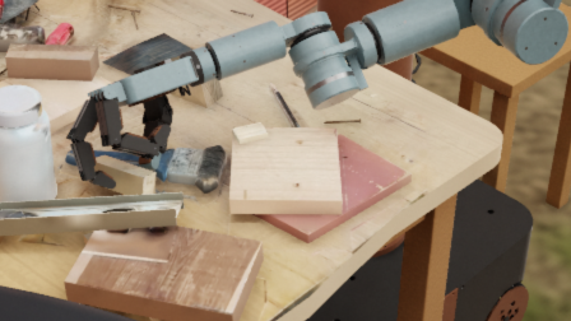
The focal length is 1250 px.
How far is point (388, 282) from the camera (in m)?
2.096
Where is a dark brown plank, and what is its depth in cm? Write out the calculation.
Location: (166, 274)
Edge pixels: (80, 254), (252, 288)
Apparent size = √((252 - 80)² + (288 - 254)²) = 175 px
Physical size ≈ 19.5 cm
Depth = focal length × physical size / apparent size = 1250 × 19.5 / 175 = 139.3 cm
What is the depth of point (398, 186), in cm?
153.6
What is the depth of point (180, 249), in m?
1.386
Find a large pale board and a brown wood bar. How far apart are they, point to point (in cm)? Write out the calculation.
Large pale board: at (264, 167), depth ≈ 151.5 cm
Brown wood bar: at (31, 68), depth ≈ 168.1 cm
Difference in the image plane ≈ 34.6 cm
Depth difference = 168.1 - 151.5 = 16.6 cm
Straight-line distance = √(difference in the image plane² + depth difference²) = √(34.6² + 16.6²) = 38.4 cm
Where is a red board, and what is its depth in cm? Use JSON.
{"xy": [370, 187], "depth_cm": 152.0}
